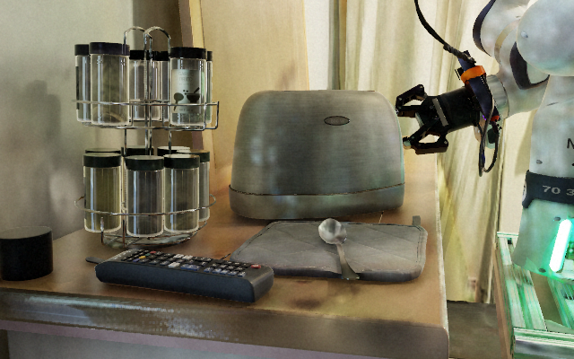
Looking through the camera, the silver toaster at pixel [271, 160] is about 0.802 meters away.
Looking through the camera, the wire rack at pixel [175, 239] is about 0.712 meters away.
For point [56, 68] versus the black remote control at pixel [221, 271], closer to the camera is the black remote control at pixel [221, 271].
The depth of point [69, 143] is 0.800 meters.
The camera sees point [213, 317] at a depth of 0.509 meters.
